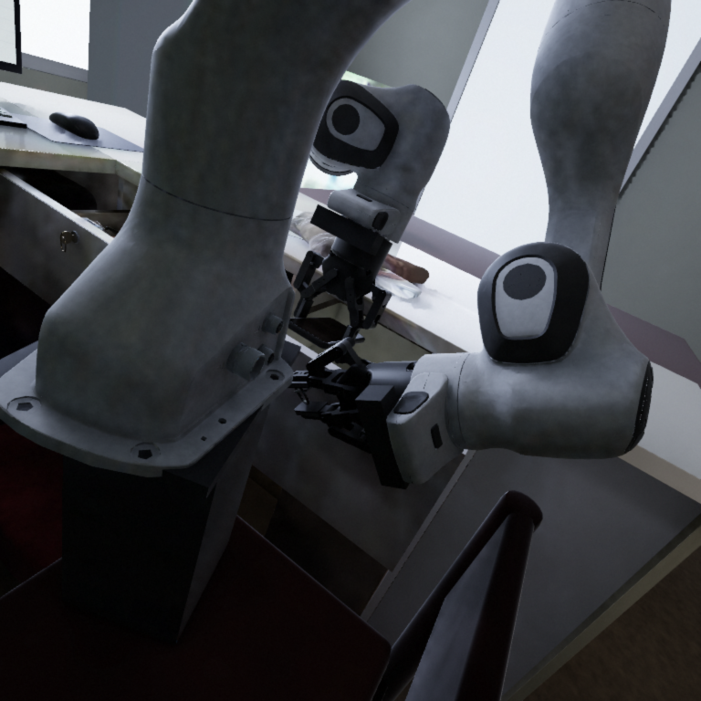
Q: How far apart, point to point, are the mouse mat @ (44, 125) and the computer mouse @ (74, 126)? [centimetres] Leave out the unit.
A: 6.8
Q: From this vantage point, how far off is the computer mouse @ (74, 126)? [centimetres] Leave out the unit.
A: 85.3
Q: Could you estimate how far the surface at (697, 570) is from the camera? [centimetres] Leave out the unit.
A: 153.6
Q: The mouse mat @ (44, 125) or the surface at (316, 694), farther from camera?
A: mouse mat @ (44, 125)
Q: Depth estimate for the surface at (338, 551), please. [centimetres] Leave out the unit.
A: 73.3
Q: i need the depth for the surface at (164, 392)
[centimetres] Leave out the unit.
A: 25.7
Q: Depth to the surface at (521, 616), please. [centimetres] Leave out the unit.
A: 73.2
